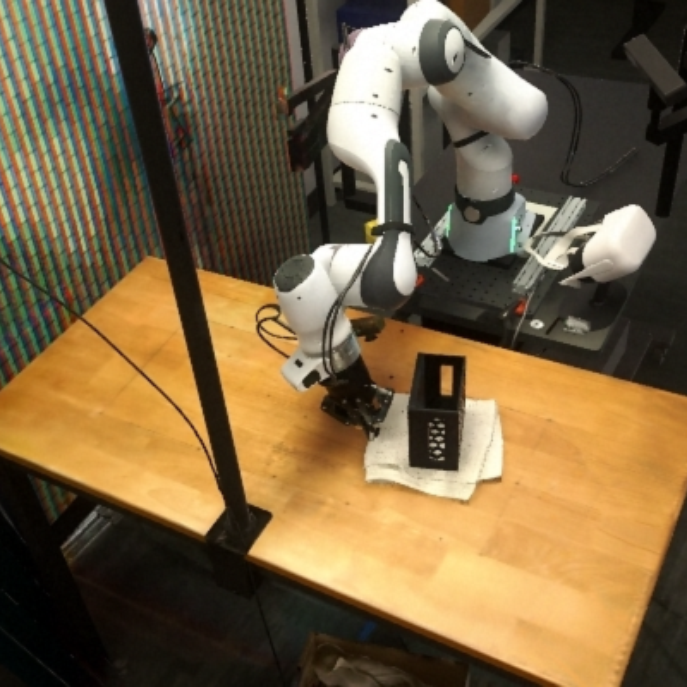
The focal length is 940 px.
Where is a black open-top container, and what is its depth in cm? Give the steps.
Location: (425, 394)
Edges: (431, 468), (441, 354)
Size in pixels = sqrt((441 - 431)^2 + (468 - 354)^2) = 114 px
Physical size ≈ 18.6 cm
Distance = focal length * physical size / size in pixels = 940 * 18.6 / 114 = 153.4 cm
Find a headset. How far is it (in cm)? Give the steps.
Location: (608, 239)
Edges: (546, 266), (655, 231)
Size in pixels = sqrt((655 - 546)^2 + (266 - 231)^2) = 114 px
Physical size ≈ 20.9 cm
Distance = focal length * physical size / size in pixels = 940 * 20.9 / 114 = 172.3 cm
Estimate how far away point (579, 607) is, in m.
1.306
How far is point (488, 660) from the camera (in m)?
1.275
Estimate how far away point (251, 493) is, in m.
1.538
